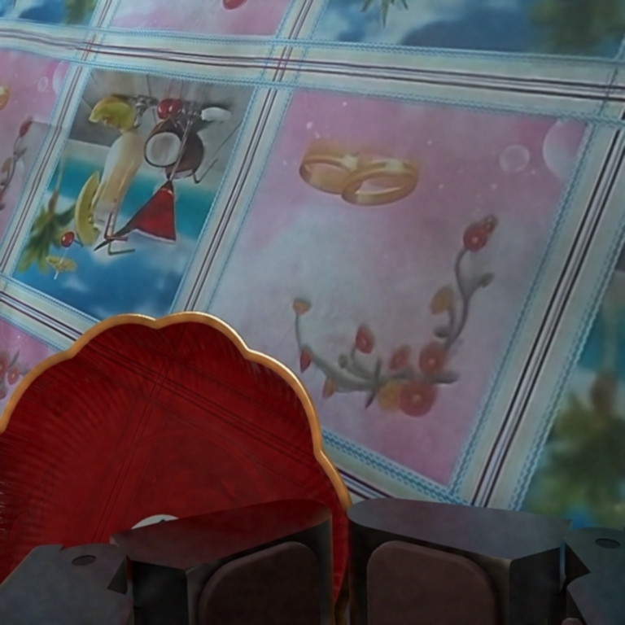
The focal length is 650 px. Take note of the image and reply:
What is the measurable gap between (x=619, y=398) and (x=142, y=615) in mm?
139

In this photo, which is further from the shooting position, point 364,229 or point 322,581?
point 364,229

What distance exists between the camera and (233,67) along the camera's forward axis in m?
0.303

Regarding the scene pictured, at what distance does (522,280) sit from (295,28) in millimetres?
158

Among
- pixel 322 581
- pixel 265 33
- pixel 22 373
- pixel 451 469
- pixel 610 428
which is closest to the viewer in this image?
pixel 322 581

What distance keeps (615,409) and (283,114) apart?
0.581ft

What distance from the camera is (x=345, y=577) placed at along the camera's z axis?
6.59 inches

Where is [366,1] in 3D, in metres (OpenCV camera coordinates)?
(0.022, -0.129, 0.271)

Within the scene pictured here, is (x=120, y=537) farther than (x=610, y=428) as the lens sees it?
No

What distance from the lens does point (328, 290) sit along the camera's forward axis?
247 millimetres

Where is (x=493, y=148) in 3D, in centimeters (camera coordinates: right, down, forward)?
(6.3, -5.7, 22.5)

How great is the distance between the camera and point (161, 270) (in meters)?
0.297

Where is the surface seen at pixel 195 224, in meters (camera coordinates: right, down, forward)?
(-0.052, -0.040, 0.292)

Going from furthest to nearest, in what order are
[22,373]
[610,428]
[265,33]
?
1. [22,373]
2. [265,33]
3. [610,428]

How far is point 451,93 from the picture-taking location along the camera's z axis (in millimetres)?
239

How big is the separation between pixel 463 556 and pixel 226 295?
0.159 metres

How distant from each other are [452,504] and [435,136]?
134mm

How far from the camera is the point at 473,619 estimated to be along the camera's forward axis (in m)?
0.140

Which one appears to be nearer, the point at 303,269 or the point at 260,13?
the point at 303,269

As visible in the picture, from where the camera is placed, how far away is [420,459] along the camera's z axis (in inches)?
8.40

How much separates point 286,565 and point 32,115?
332 mm

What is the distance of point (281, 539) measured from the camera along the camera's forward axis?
0.152m

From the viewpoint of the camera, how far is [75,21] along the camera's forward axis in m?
0.383
